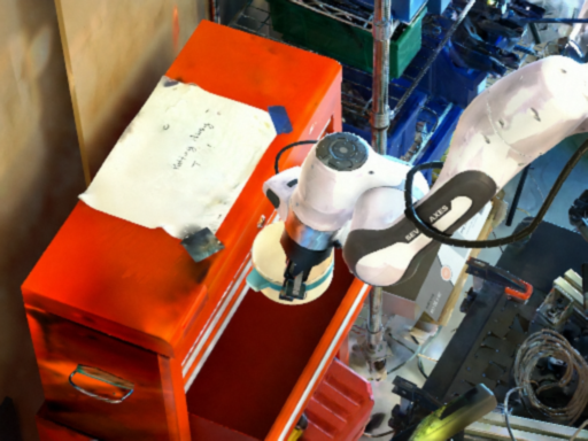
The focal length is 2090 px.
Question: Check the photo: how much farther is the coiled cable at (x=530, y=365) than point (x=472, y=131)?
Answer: 0.53 m

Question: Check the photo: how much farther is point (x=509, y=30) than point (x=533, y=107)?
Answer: 1.16 m

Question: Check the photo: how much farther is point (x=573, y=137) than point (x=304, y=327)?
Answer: 1.11 m

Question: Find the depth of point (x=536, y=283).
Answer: 3.34 m

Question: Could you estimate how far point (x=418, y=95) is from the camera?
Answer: 3.70 m

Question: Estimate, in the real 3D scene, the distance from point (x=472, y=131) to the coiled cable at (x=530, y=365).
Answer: 0.64 m

